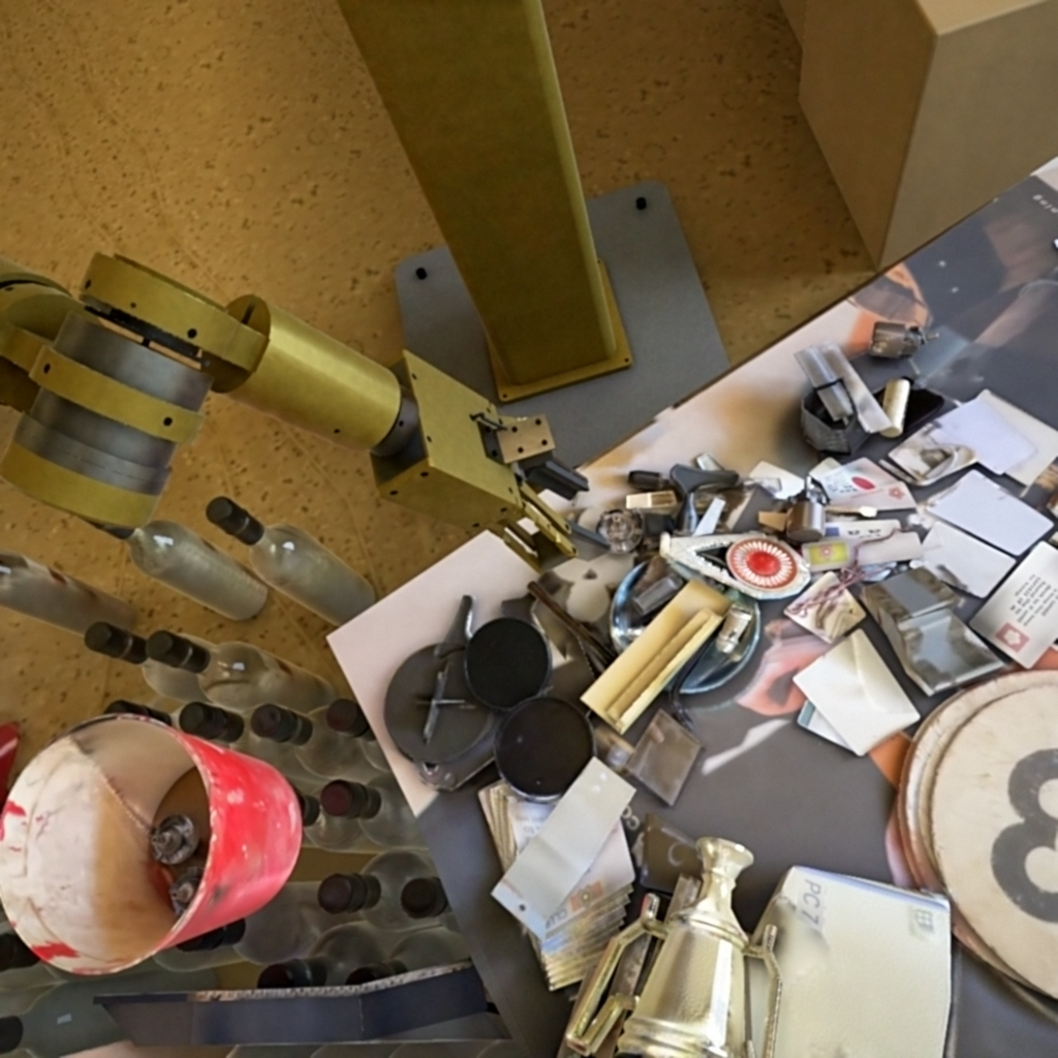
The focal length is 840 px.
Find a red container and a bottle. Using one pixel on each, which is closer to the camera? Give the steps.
Red container: pixel (91, 897), depth ≈ 65.0 cm
Bottle: pixel (176, 548), depth ≈ 101.8 cm
Comparison: 65.0 < 101.8
Closer to the camera: red container
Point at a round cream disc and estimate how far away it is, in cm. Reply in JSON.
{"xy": [924, 806], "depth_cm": 57.8}
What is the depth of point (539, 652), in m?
0.668
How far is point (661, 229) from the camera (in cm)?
126.1
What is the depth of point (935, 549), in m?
0.661
